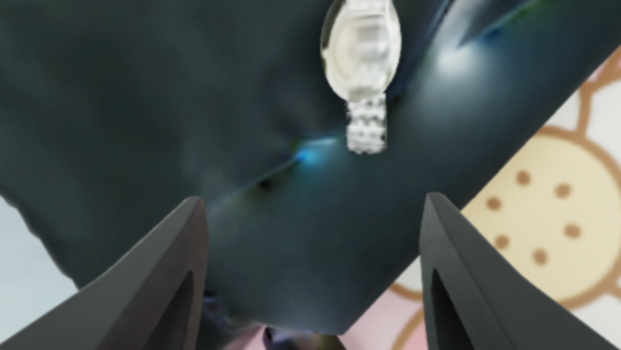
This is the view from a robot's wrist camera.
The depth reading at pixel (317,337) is 23 cm.
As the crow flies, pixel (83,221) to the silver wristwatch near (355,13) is 13 cm.
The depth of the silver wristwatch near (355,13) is 17 cm.
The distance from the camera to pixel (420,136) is 19 cm.
